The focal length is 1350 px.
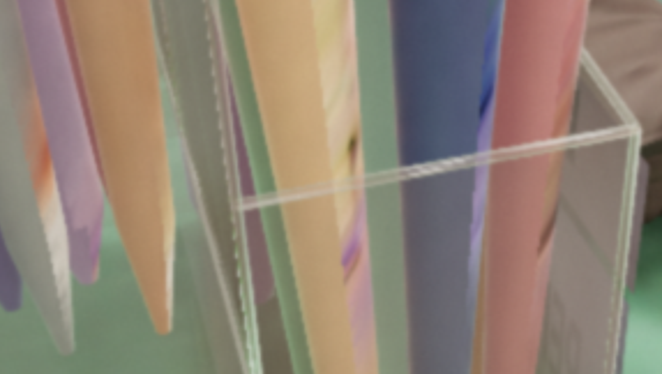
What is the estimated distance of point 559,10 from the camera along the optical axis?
0.149m

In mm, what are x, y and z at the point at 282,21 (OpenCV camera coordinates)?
(-5, -17, 136)

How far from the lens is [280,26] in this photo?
0.136 metres

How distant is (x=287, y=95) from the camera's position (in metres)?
0.143

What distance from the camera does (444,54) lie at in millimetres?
142

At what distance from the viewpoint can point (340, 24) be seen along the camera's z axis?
139 mm

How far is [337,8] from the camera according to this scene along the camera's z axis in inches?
5.40

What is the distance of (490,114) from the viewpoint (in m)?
0.152

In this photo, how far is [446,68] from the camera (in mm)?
143

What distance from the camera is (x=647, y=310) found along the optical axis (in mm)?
272
